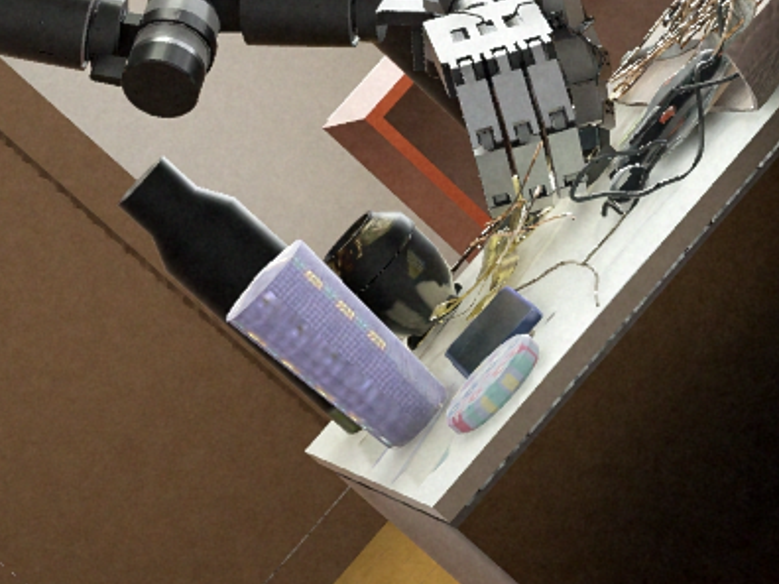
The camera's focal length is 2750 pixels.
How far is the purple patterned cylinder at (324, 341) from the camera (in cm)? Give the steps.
Real span: about 18.3 cm
Endpoints: (258, 275), (417, 434)
Span in the image = sqrt((417 - 258)^2 + (434 - 275)^2) = 225 px
Distance = focal length * real span / span in the image = 2750 * 18.3 / 225 = 223.7 cm
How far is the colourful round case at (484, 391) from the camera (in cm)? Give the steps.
Real span: about 9.2 cm
Endpoints: (450, 426), (534, 342)
Span in the image = sqrt((534 - 450)^2 + (426 - 342)^2) = 119 px
Distance = focal length * real span / span in the image = 2750 * 9.2 / 119 = 212.6 cm
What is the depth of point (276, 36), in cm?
265.5
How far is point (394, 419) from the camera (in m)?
2.24
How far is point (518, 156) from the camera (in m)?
2.36
